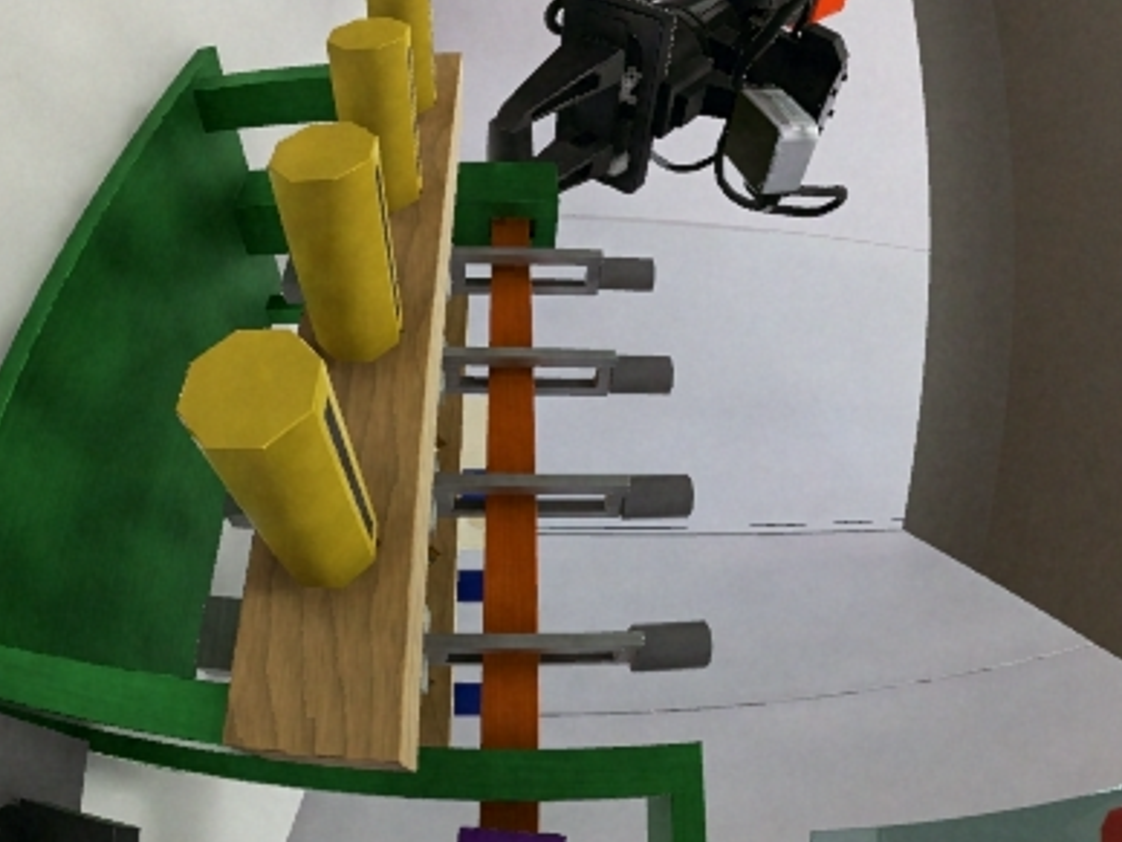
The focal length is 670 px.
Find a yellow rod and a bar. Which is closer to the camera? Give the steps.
Yellow rod: at (313, 490), depth ~ 7.6 cm
Bar: at (516, 591), depth ~ 16.8 cm
Compare the depths: 7.6 < 16.8
Closer: yellow rod
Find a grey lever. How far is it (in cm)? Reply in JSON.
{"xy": [608, 363], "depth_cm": 20.2}
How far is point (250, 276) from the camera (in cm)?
26.3
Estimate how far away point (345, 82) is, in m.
0.119
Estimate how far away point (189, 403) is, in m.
0.067
